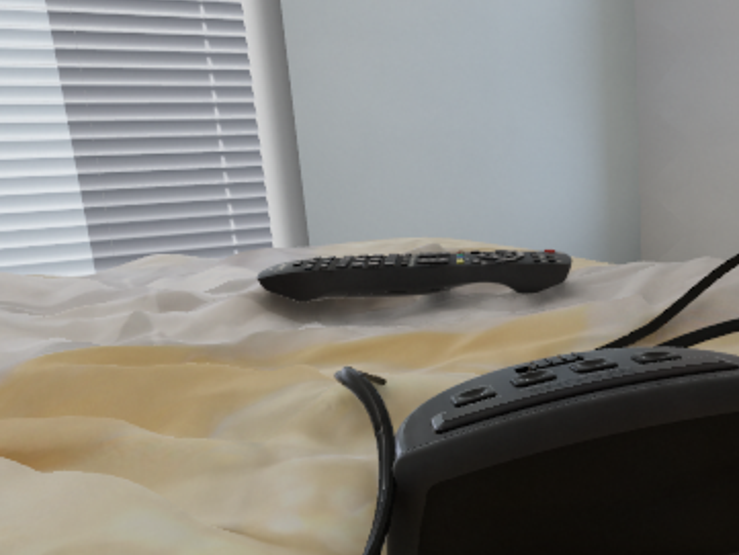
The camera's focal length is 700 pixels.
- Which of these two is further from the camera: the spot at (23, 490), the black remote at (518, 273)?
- The black remote at (518, 273)
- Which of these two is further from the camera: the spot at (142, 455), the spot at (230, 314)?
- The spot at (230, 314)
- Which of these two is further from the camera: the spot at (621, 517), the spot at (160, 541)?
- The spot at (160, 541)
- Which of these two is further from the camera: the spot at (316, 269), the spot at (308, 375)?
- The spot at (316, 269)
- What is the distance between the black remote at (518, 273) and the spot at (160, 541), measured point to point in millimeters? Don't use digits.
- Three hundred twenty-six millimetres
